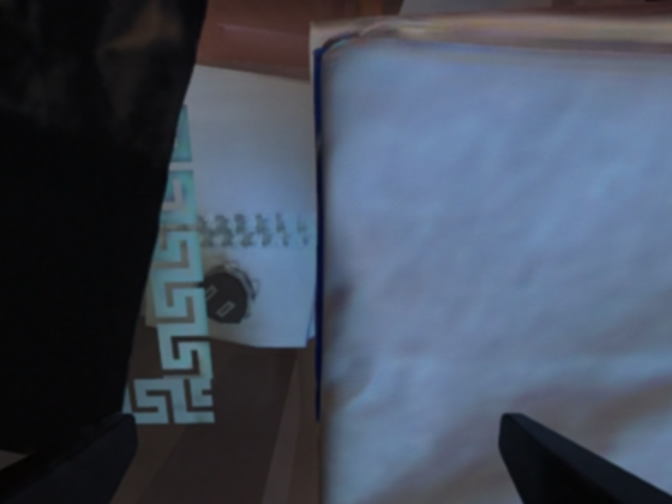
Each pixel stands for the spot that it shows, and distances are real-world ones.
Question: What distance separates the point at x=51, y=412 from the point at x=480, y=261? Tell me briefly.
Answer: Approximately 27.4 cm.

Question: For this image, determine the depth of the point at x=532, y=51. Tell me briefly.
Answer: 12.4 cm from the camera.

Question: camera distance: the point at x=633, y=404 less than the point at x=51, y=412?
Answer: Yes.

